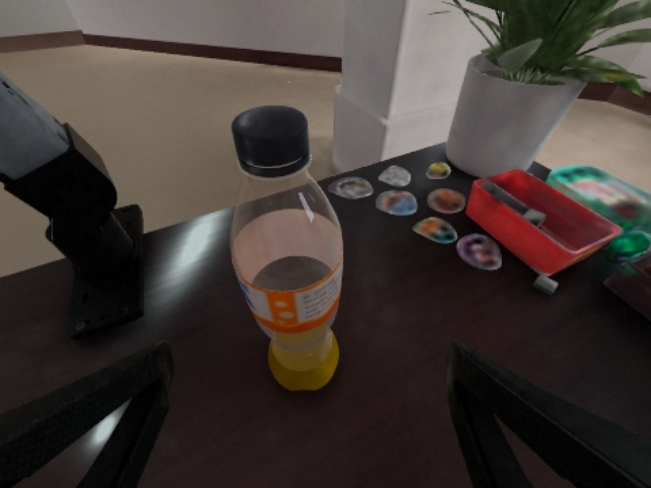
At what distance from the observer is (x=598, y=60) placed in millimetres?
372

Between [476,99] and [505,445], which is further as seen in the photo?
[476,99]

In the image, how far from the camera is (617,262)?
0.347m

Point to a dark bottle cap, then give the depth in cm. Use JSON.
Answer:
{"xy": [262, 128], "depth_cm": 10.1}

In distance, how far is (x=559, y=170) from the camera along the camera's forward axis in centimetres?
42.0

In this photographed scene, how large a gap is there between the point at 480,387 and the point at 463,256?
1.062 ft

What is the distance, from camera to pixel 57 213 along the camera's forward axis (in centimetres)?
25.8

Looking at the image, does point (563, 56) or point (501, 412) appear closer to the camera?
point (501, 412)

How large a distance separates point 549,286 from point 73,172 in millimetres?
501

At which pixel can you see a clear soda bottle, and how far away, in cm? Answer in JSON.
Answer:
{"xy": [304, 237], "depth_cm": 12.6}

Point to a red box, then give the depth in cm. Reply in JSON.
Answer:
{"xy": [573, 244], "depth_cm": 38.0}

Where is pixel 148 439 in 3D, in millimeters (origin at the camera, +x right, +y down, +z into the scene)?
(-52, 58, 85)

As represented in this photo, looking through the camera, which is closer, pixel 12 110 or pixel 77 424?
pixel 77 424

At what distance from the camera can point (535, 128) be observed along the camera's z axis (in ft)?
1.337

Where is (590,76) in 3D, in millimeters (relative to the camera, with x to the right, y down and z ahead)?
(325, -206, 359)

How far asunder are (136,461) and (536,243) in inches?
15.76

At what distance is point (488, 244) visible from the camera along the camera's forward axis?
38.6 centimetres

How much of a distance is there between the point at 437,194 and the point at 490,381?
0.424 meters

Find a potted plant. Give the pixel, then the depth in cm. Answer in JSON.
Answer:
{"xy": [501, 105], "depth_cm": 39.9}

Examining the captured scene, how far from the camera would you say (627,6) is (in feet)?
1.146

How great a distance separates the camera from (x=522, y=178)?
0.416 metres
